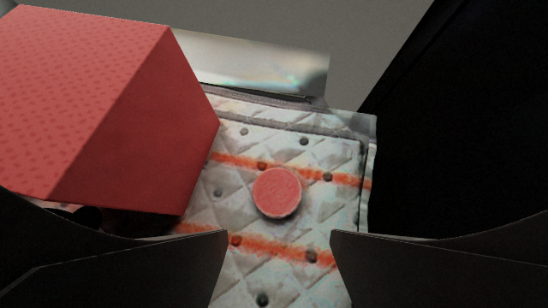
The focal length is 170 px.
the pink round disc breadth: 1.7 inches
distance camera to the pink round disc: 5.8 inches
